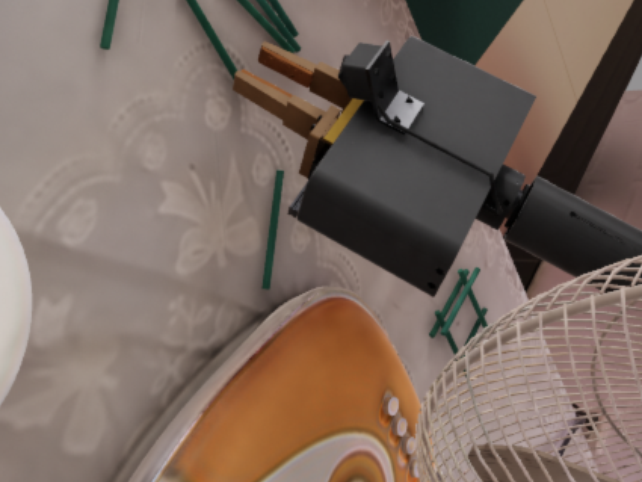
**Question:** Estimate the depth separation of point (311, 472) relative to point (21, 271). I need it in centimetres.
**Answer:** 22.6

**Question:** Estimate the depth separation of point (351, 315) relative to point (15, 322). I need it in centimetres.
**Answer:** 27.3

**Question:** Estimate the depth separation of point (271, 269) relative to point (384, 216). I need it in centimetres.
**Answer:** 10.8

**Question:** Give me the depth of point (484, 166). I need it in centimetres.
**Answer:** 49.8

